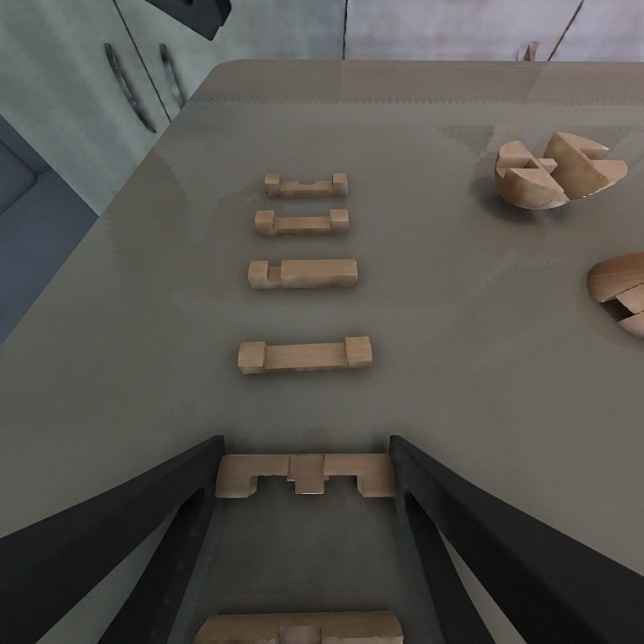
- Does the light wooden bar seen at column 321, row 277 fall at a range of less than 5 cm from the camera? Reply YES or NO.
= NO
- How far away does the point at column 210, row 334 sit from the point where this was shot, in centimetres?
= 11.3
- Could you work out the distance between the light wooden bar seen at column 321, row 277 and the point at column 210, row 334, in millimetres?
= 62
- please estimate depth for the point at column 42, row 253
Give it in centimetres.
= 84.1
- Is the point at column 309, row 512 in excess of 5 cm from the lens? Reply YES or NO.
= YES
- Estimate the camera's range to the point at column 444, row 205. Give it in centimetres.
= 16.0
